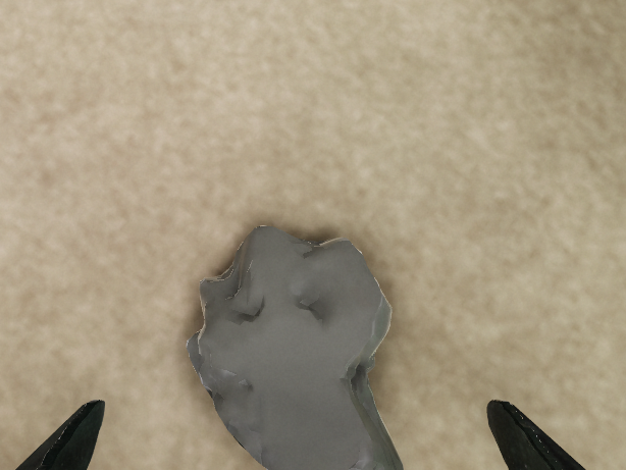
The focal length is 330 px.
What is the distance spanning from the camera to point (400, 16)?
129 mm

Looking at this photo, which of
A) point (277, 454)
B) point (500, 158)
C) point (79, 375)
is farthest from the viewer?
point (500, 158)

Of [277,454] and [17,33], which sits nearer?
[277,454]

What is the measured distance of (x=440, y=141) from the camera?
0.127 meters

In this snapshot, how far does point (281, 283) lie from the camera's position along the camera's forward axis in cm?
9.9

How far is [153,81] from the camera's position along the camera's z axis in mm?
118

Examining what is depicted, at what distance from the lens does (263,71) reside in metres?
0.122

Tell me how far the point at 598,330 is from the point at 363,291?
0.092 m

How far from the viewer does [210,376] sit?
0.310ft

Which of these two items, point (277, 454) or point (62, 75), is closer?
point (277, 454)

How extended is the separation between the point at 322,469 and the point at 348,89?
0.399 ft

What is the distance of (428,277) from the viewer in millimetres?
123

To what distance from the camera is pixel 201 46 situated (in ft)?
0.395

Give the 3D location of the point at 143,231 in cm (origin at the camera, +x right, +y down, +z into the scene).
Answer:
(-6.2, -0.1, 11.4)

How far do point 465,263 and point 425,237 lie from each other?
17mm

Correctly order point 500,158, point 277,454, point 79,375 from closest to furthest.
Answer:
1. point 277,454
2. point 79,375
3. point 500,158

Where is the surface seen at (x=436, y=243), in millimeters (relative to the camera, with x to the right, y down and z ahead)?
(44, 3, 124)

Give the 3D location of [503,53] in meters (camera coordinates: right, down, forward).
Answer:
(0.072, -0.070, 0.132)

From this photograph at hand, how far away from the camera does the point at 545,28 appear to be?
13.4 cm

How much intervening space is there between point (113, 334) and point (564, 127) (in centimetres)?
18.1

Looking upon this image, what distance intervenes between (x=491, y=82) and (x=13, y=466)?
218 millimetres

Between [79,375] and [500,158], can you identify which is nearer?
[79,375]

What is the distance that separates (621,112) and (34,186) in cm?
22.1
